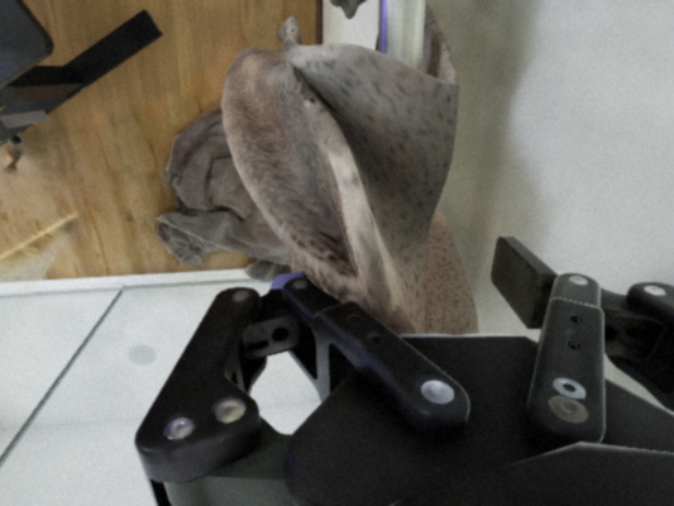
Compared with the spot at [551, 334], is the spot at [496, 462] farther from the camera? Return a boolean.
false
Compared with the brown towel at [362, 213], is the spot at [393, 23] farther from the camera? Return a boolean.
true
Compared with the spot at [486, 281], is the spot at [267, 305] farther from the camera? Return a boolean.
false
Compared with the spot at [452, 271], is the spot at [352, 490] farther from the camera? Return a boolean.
false
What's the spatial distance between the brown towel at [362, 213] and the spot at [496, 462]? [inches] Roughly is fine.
2 inches
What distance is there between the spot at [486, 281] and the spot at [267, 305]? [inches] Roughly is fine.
7 inches
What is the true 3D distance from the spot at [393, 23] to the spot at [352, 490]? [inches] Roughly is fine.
6 inches
